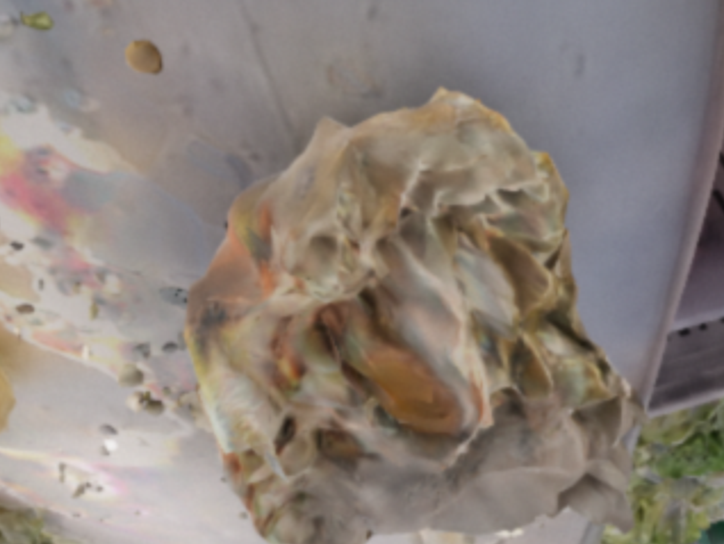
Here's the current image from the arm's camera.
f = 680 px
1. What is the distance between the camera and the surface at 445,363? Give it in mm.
150 mm or so.
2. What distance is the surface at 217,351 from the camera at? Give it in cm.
Looks like 15.8 cm.
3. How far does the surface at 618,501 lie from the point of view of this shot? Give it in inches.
I'd say 6.1 in.
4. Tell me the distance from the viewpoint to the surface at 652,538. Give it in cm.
Its depth is about 75.3 cm.
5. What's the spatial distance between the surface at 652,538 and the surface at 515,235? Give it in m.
Around 0.762 m, point to point.
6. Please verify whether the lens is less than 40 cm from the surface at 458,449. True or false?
True
